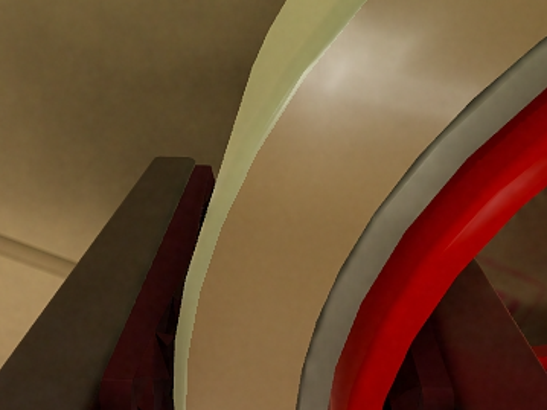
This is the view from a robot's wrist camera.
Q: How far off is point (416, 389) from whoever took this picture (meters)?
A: Somewhere near 0.036 meters.
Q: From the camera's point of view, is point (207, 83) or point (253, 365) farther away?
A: Point (207, 83), it's more distant.
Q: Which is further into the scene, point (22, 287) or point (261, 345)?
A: Point (22, 287), I'd say.
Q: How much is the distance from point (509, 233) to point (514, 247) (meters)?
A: About 0.003 meters, straight-line.
